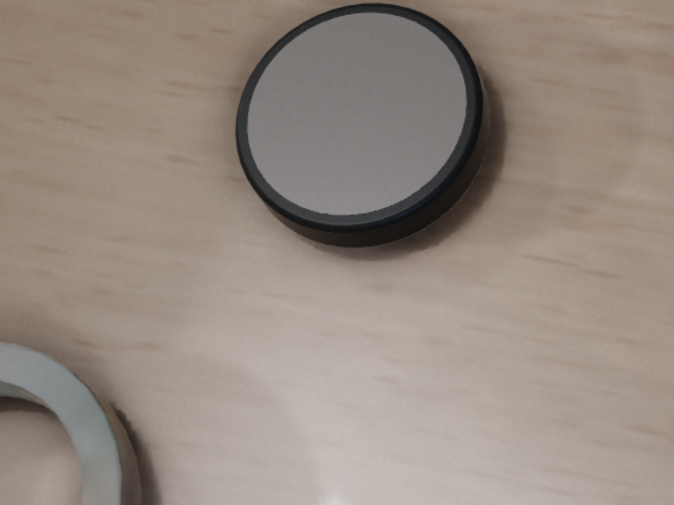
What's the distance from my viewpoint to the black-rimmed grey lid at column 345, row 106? 14.3 inches.
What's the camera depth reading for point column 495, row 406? 13.5 inches.
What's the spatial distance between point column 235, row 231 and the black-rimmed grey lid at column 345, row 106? 1.3 inches.
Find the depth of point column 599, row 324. 13.6 inches.
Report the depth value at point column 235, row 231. 14.6 inches.
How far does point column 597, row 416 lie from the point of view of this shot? 13.3 inches.
